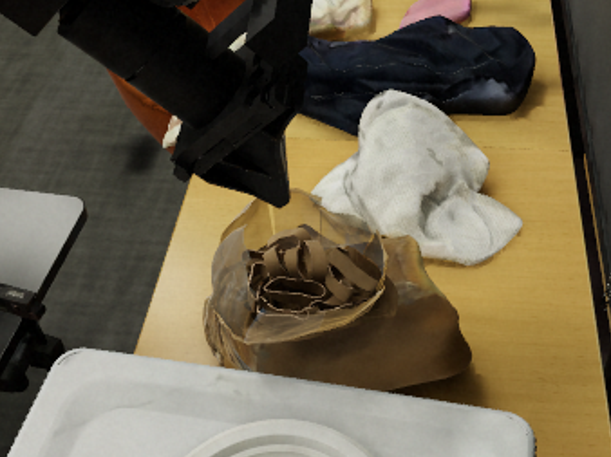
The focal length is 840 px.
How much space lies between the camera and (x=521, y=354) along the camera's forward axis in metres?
0.819

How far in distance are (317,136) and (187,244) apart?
0.752 feet

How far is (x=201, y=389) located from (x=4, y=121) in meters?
1.876

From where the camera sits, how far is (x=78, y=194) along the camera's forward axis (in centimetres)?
209.2

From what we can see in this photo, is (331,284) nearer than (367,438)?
No

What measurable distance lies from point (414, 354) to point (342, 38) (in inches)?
23.63

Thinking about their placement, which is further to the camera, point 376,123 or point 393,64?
point 393,64

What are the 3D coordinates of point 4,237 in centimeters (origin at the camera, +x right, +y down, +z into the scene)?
(-33.0, 1.0, 93.5)

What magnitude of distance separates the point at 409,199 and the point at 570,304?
0.656 feet

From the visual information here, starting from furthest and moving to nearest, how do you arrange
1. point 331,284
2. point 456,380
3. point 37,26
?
1. point 456,380
2. point 331,284
3. point 37,26

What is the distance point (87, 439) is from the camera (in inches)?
23.96

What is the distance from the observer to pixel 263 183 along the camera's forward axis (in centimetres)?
60.7

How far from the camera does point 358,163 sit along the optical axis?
962 millimetres

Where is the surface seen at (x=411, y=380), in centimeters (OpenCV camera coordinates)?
(9.7, 13.9, 77.3)

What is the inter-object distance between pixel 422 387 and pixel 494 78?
1.463 feet

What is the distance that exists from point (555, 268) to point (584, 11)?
1.688 feet

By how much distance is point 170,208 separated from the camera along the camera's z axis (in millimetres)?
2041

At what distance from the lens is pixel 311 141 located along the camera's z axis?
3.447 feet

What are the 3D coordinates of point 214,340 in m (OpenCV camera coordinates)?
(-0.085, 0.105, 0.797)

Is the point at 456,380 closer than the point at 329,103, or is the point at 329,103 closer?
the point at 456,380

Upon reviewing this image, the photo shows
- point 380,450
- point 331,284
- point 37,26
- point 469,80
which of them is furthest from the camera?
point 469,80

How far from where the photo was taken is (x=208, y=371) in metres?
0.637

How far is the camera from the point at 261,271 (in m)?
0.733
